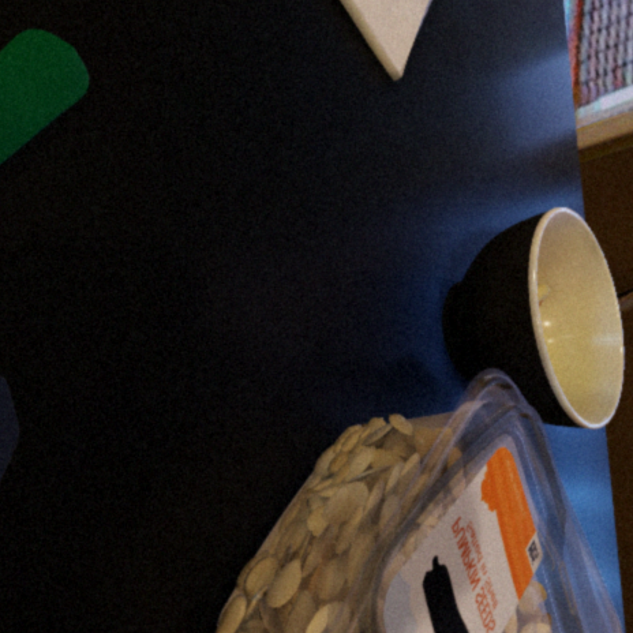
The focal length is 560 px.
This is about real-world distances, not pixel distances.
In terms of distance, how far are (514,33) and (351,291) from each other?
1.032 ft

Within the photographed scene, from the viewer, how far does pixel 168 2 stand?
20.8 centimetres

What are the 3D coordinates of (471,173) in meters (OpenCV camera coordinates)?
(0.099, -0.091, 0.357)

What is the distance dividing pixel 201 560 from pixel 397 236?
0.179 metres

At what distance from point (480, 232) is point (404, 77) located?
0.106 metres

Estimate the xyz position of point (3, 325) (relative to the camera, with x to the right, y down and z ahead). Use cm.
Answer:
(-8.5, 0.2, 15.4)

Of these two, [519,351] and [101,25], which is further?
[519,351]

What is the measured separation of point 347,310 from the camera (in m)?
0.255

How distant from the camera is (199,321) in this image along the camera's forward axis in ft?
0.651

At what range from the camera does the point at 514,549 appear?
7.97 inches

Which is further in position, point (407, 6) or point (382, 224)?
point (407, 6)

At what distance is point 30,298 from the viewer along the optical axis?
0.160 meters

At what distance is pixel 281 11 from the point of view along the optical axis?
25.1 centimetres

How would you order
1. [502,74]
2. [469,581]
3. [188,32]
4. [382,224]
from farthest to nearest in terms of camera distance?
[502,74], [382,224], [188,32], [469,581]

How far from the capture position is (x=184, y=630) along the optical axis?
179 millimetres

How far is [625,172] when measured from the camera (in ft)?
3.463

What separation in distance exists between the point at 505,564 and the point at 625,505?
93.9 cm
